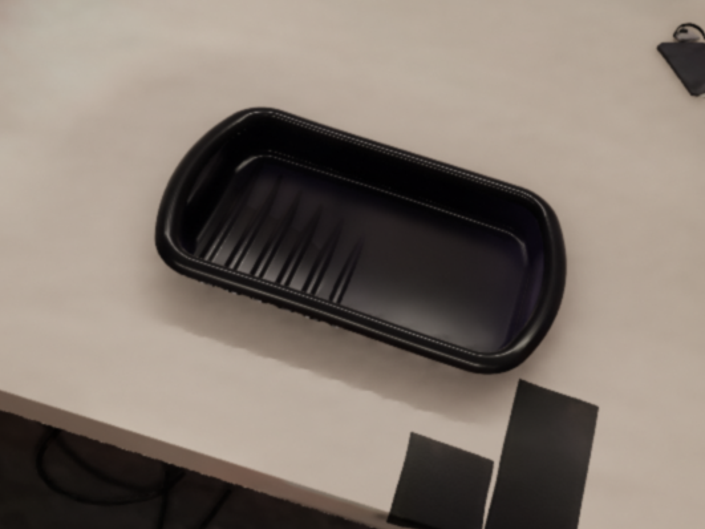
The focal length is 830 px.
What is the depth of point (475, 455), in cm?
46.5
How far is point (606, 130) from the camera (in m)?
0.629
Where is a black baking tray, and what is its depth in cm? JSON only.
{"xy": [401, 275], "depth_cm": 52.4}
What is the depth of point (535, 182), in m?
0.589
